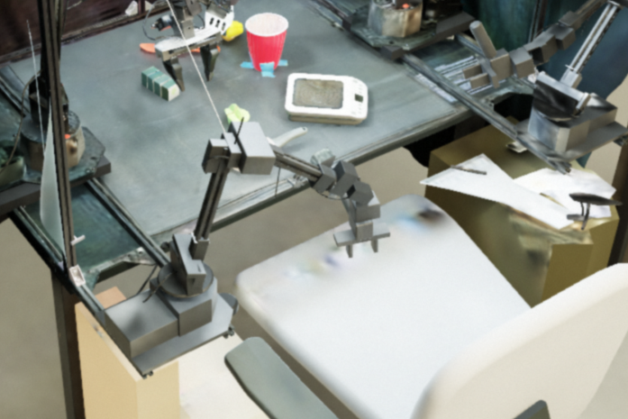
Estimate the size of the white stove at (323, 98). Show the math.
Physical size ≈ 18.4 cm
Edge pixels: (285, 96), (367, 102)
Apparent size = sqrt((367 - 285)^2 + (102 - 96)^2) = 82 px
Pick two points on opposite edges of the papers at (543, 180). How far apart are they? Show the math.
Physical size ≈ 13.4 cm
Edge pixels: (515, 182), (573, 178)
Apparent size = sqrt((573 - 515)^2 + (182 - 178)^2) = 58 px
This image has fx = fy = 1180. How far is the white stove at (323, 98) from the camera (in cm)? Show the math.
Distance = focal length * physical size / apparent size = 1180 * 18.4 / 82 = 264.8 cm
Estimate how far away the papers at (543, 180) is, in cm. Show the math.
Distance = focal length * physical size / apparent size = 1180 * 13.4 / 58 = 272.6 cm
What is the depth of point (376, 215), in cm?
212.9
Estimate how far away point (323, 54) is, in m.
2.866
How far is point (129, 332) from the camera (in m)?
2.043
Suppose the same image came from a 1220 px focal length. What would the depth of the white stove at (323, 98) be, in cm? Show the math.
Distance = focal length * physical size / apparent size = 1220 * 18.4 / 82 = 273.8 cm
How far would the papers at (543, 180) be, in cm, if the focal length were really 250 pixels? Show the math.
Distance = focal length * physical size / apparent size = 250 * 13.4 / 58 = 57.8 cm
